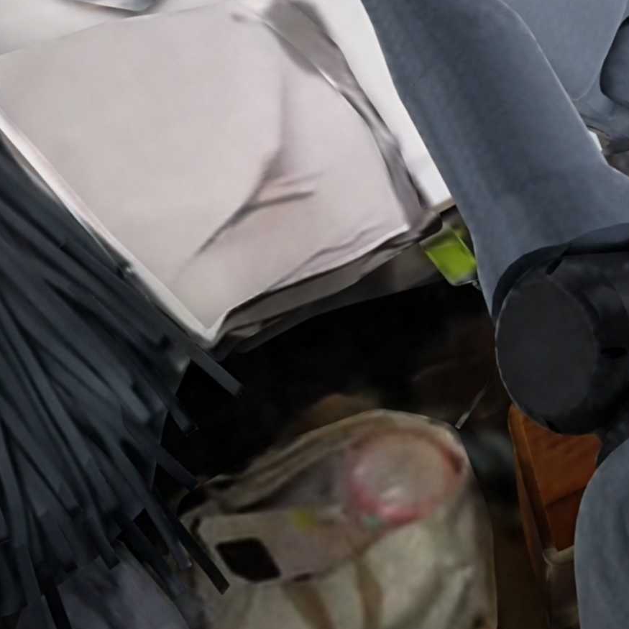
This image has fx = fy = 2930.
Question: Along the viewing direction, how far away is the spot at (44, 439)? Tell me briefly.
Answer: The camera is 7.2 ft from the spot at (44, 439).

Question: What's the distance to the spot at (83, 29) from the camera position? Tell me briefly.
Answer: Roughly 7.8 ft from the viewpoint.

Question: the depth at the spot at (528, 79)? Tell me briefly.
Answer: Maybe 5.6 ft.

Question: Work out how far the spot at (361, 471) is from the camera's viewpoint. Tell me briefly.
Answer: Approximately 8.3 ft.

Question: Which sits in front relative to the camera, the spot at (509, 21) or the spot at (355, 186)? Tell me briefly.
Answer: The spot at (509, 21) is closer.

